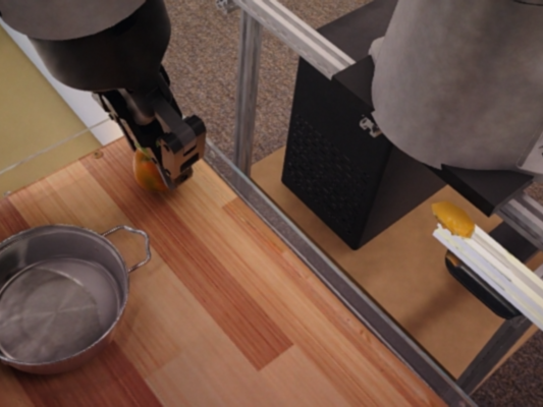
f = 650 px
(1) Give me the range from the camera to the steel pot at column 30, row 326.
Solution: The depth is 40.9 centimeters.
(2) Based on this photo, what's the distance between the point at column 266, row 104 and the steel pot at column 30, row 326?
Solution: Straight line: 94.4 centimeters.
(3) How much further away from here is the point at column 380, row 160 than the point at column 138, row 324?
Solution: Around 32.5 centimeters deeper.
(4) How far is it from the point at column 379, row 32 over to the point at column 512, row 30?
Solution: They're about 36.9 centimeters apart.
(5) Find the distance between the point at column 193, row 191 and the camera.
Solution: It's 48.6 centimeters away.
(6) What's the camera's distance to the point at column 379, row 32?
Solution: The point at column 379, row 32 sits about 75.9 centimeters away.
(7) distance the point at column 380, row 160 and the point at column 332, row 381
Solution: About 38.4 centimeters apart.
(8) what is distance between the point at column 138, row 324 and the point at column 193, row 191
Solution: It comes to 11.4 centimeters.
